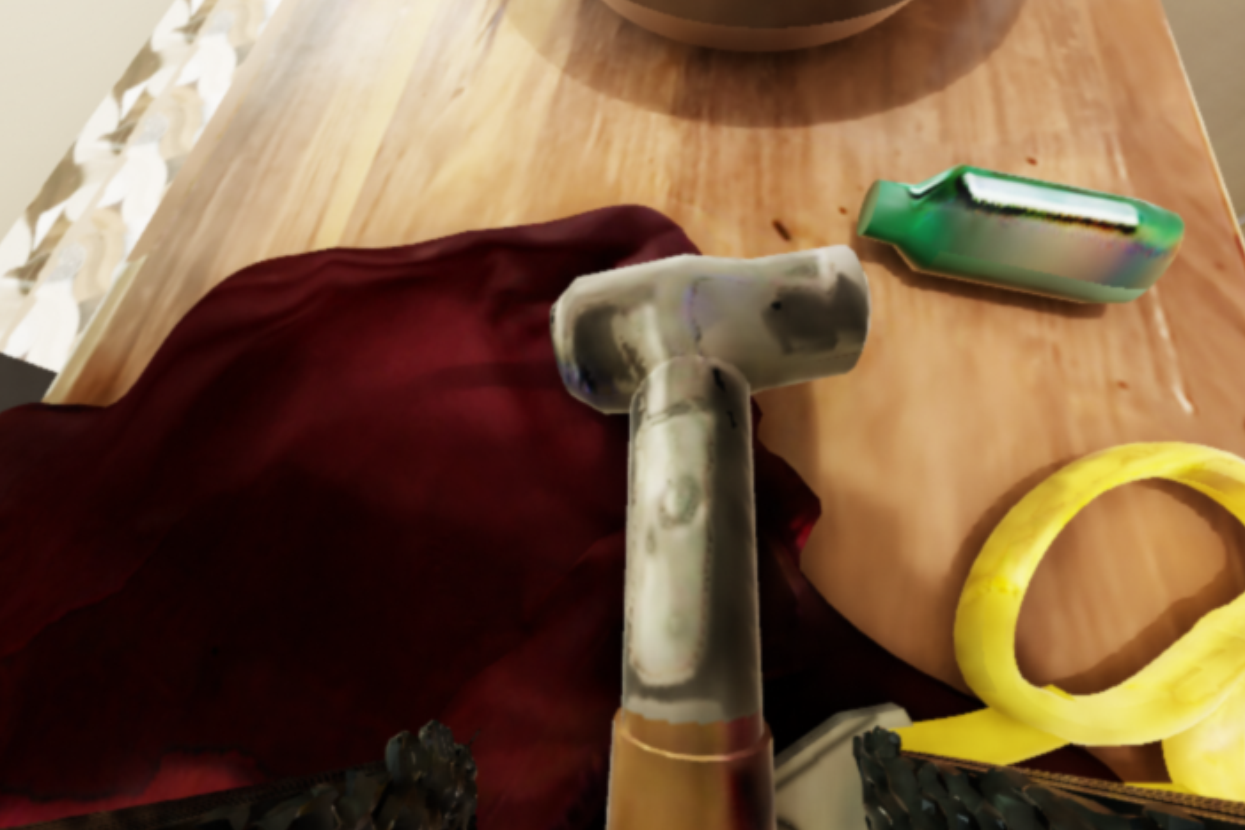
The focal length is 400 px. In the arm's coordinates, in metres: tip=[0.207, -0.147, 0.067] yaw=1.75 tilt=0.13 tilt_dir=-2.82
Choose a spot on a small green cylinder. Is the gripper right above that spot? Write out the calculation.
Small green cylinder: pixel (992, 231)
Where the gripper would land: (659, 742)
Error right in the image ≈ 0.083 m
Error up in the image ≈ 0.112 m
Image right, in the arm's axes = (cos(yaw), sin(yaw)) = (cos(1.75), sin(1.75)) = (-0.178, 0.984)
Image up, in the arm's axes = (-sin(yaw), cos(yaw)) = (-0.984, -0.178)
Move = error right * image right + error up * image up = 0.083 * (-0.178, 0.984) + 0.112 * (-0.984, -0.178) = (-0.125, 0.062) m
New position = tip + move = (0.207, -0.147) + (-0.125, 0.062) = (0.082, -0.085) m
Distance to move = sqrt((-0.125)^2 + 0.062^2) = 0.140 m
Lined up (within 0.02 m)? 0.140 >= 0.02, so no
